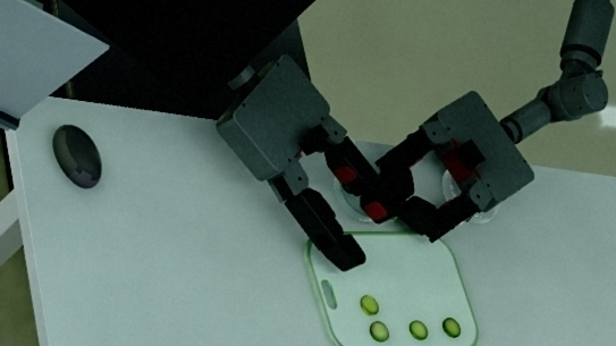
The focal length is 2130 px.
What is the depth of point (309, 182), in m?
3.253
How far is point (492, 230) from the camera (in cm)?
345.1
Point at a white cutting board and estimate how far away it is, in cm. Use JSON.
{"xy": [413, 287], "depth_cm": 327.6}
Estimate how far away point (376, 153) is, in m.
3.369
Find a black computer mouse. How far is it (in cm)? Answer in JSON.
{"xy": [79, 155], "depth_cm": 296.3}
